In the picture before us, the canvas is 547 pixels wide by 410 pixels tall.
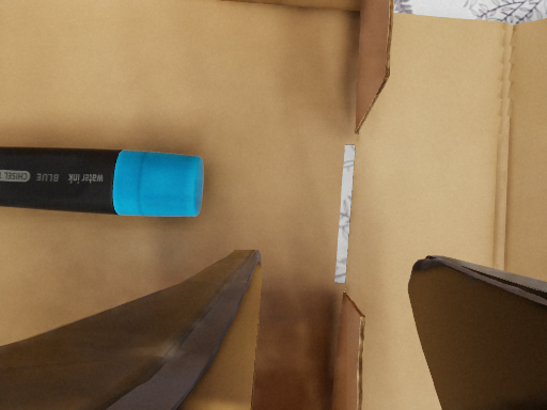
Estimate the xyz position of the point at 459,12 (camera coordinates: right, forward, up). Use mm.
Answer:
(83, 200, 86)

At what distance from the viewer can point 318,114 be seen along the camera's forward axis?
7.66 inches

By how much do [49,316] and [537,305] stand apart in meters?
0.187

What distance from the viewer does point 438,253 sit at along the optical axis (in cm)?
18.8

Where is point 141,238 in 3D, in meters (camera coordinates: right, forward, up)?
(-0.056, 0.190, -0.014)

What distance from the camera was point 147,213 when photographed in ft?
0.580

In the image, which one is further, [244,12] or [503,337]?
[244,12]

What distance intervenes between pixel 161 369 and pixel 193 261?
0.544 feet

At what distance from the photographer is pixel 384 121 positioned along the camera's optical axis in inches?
7.63

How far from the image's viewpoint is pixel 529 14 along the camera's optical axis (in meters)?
0.200

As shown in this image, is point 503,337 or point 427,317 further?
point 427,317

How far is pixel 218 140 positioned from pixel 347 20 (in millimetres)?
78

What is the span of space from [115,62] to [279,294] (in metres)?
0.124

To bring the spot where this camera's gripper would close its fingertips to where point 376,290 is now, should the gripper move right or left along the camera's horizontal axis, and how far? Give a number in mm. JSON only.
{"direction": "right", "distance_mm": 30}

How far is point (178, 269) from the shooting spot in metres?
0.189

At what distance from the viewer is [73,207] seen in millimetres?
178

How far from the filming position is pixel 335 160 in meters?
0.193

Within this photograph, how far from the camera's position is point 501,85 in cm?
19.4

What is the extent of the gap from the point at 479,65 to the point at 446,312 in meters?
0.154

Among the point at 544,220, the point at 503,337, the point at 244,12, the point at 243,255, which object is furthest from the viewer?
the point at 244,12

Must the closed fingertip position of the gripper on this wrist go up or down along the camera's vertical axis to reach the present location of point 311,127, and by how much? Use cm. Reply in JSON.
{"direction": "up", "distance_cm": 4.1}

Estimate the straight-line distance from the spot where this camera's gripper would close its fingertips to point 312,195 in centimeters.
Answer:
10.3

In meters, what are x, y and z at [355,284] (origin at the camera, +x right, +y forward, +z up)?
(0.034, 0.188, -0.033)

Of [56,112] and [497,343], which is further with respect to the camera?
[56,112]

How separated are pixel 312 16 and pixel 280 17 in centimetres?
1.4

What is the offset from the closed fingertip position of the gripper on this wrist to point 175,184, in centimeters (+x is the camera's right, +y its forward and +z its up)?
(-5.1, 8.4, 1.6)

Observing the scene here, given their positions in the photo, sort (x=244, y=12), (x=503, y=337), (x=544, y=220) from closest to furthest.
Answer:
(x=503, y=337) → (x=544, y=220) → (x=244, y=12)
